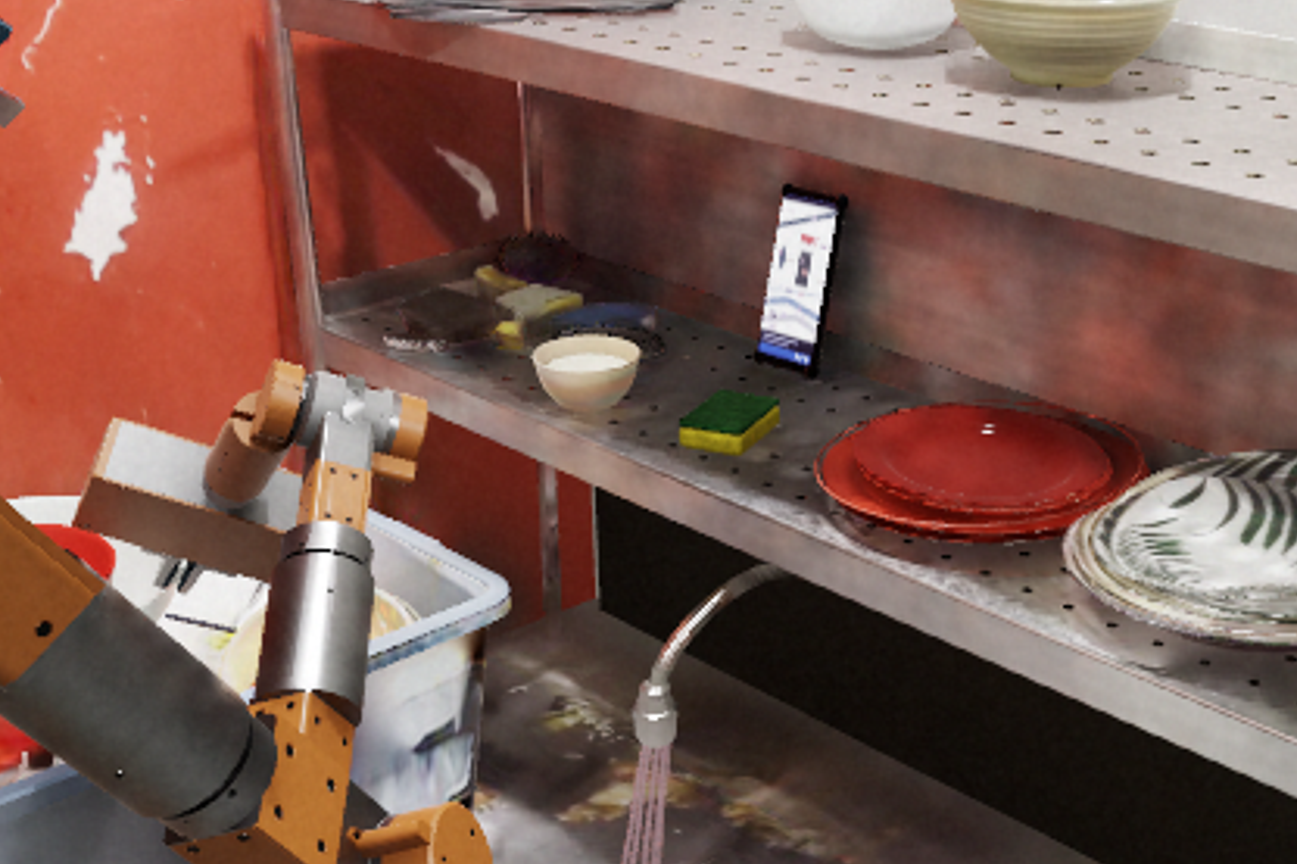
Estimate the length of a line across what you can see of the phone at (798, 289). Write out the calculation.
Actual size ≈ 15.9 cm
Opposite edges: (785, 370), (816, 190)
Size in the image = √((816 − 785)² + (370 − 190)²) = 183 px
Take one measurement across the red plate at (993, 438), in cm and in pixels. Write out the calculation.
Actual size ≈ 18.9 cm
Opposite edges: (855, 455), (1106, 455)
Size in the image = 1106 − 855 = 251 px
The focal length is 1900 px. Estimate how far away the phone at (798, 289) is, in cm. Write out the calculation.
Distance from the camera = focal length × actual size / size in the image = 1900 × 15.9 / 183 = 165.1 cm
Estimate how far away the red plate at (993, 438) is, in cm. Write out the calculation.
Distance from the camera = focal length × actual size / size in the image = 1900 × 18.9 / 251 = 143.1 cm
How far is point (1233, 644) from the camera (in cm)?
119.5
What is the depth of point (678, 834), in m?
1.786
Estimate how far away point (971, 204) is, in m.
1.549
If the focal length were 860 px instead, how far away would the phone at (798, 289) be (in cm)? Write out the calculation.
Distance from the camera = focal length × actual size / size in the image = 860 × 15.9 / 183 = 74.7 cm
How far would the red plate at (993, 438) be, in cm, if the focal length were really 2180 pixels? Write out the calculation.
Distance from the camera = focal length × actual size / size in the image = 2180 × 18.9 / 251 = 164.2 cm
